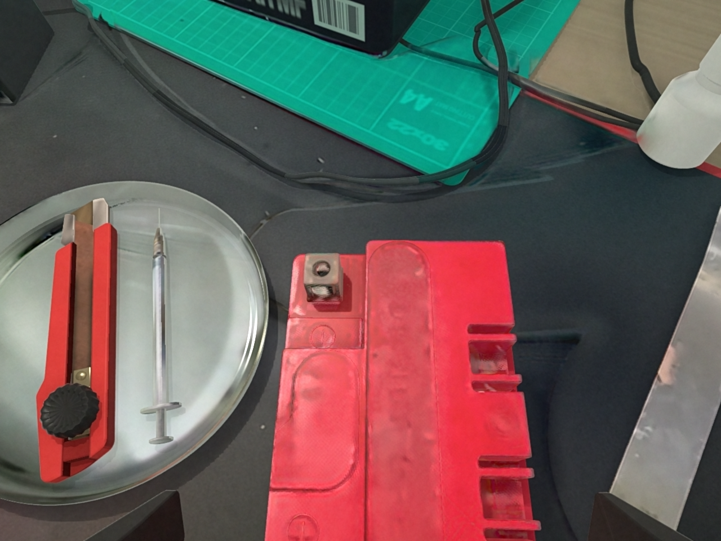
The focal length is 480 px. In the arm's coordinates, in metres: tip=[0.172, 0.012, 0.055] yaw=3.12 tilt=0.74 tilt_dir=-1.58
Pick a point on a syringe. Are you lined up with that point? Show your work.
Syringe: pixel (160, 370)
Going straight down, the gripper lands at: (381, 515)
Offset right in the image ~ -0.096 m
Offset up in the image ~ 0.054 m
Image right, in the arm's axes = (cos(yaw), sin(yaw)) = (cos(3.12), sin(3.12)) = (-1.000, 0.022)
Image up, in the arm's axes = (-sin(yaw), cos(yaw)) = (-0.022, -1.000)
Move = offset right * image right + offset up * image up = -0.096 * (-1.000, 0.022) + 0.054 * (-0.022, -1.000) = (0.095, -0.056) m
New position = tip + move = (0.172, 0.012) + (0.095, -0.056) = (0.267, -0.044) m
Length of the move = sqrt(0.095**2 + (-0.056)**2) = 0.110 m
Lined up (within 0.02 m)? 0.110 >= 0.02, so no
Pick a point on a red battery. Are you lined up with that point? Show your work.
Red battery: pixel (470, 386)
Going straight down, the gripper lands at: (381, 515)
Offset right in the image ~ 0.024 m
Offset up in the image ~ 0.032 m
Image right, in the arm's axes = (cos(yaw), sin(yaw)) = (cos(3.12), sin(3.12)) = (-1.000, 0.022)
Image up, in the arm's axes = (-sin(yaw), cos(yaw)) = (-0.022, -1.000)
Move = offset right * image right + offset up * image up = 0.024 * (-1.000, 0.022) + 0.032 * (-0.022, -1.000) = (-0.025, -0.031) m
New position = tip + move = (0.172, 0.012) + (-0.025, -0.031) = (0.147, -0.019) m
Length of the move = sqrt((-0.025)**2 + (-0.031)**2) = 0.040 m
Lined up (within 0.02 m)? 0.040 >= 0.02, so no
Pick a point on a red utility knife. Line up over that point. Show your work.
Red utility knife: pixel (82, 336)
Going straight down, the gripper lands at: (381, 515)
Offset right in the image ~ -0.138 m
Offset up in the image ~ 0.069 m
Image right, in the arm's axes = (cos(yaw), sin(yaw)) = (cos(3.12), sin(3.12)) = (-1.000, 0.022)
Image up, in the arm's axes = (-sin(yaw), cos(yaw)) = (-0.022, -1.000)
Move = offset right * image right + offset up * image up = -0.138 * (-1.000, 0.022) + 0.069 * (-0.022, -1.000) = (0.136, -0.072) m
New position = tip + move = (0.172, 0.012) + (0.136, -0.072) = (0.308, -0.060) m
Length of the move = sqrt(0.136**2 + (-0.072)**2) = 0.154 m
Lined up before moving (within 0.02 m)? 0.154 >= 0.02, so no
